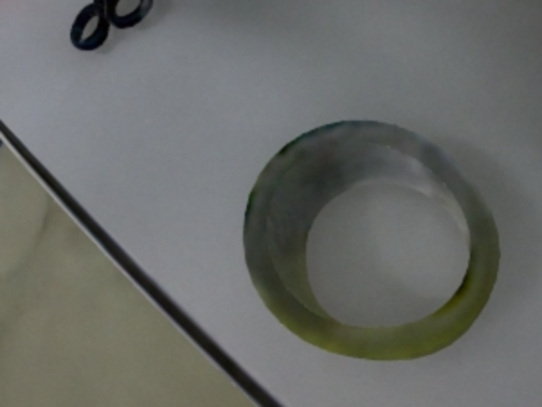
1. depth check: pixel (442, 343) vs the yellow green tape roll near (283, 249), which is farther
That would be the yellow green tape roll near (283, 249).
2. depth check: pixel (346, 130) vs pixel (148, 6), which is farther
That would be pixel (148, 6).
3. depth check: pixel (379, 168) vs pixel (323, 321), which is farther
That would be pixel (379, 168).
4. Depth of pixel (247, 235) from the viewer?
I'd say 0.158 meters.
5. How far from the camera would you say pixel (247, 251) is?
About 0.155 meters from the camera.
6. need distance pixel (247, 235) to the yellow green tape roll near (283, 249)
My estimate is 0.018 meters.
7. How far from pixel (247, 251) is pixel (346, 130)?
About 0.060 meters, straight-line.
